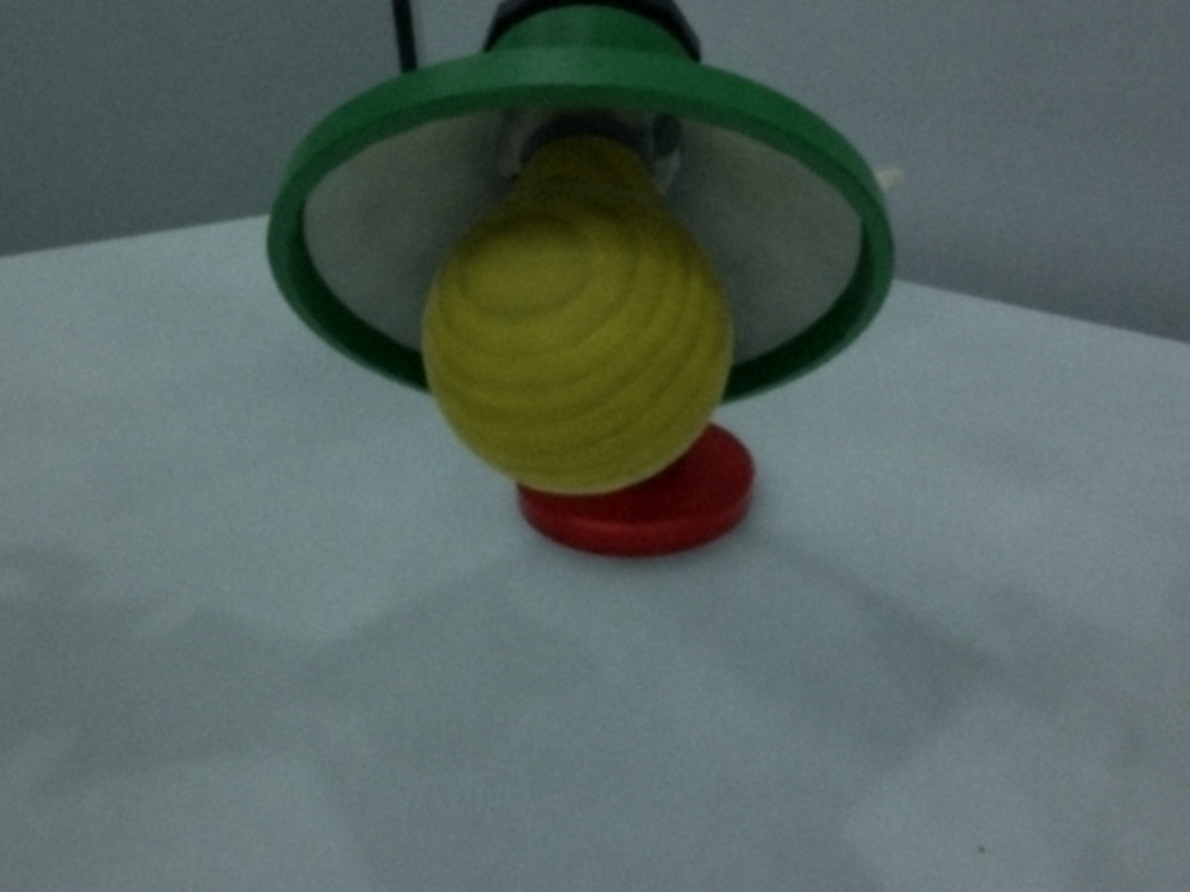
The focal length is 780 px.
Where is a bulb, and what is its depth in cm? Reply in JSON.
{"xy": [557, 370], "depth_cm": 7.9}
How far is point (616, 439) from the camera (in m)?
0.08
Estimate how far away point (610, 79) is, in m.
0.07
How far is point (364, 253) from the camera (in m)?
0.11
